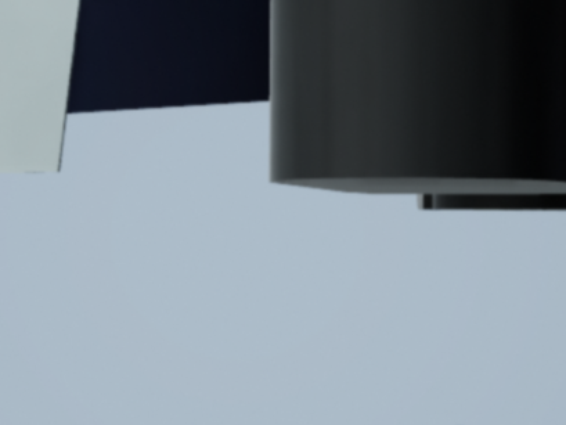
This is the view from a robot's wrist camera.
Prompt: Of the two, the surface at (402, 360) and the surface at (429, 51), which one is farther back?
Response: the surface at (402, 360)

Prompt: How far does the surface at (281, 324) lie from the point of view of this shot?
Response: 4 inches

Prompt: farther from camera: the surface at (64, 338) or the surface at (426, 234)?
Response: the surface at (64, 338)

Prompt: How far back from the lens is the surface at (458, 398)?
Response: 4 inches

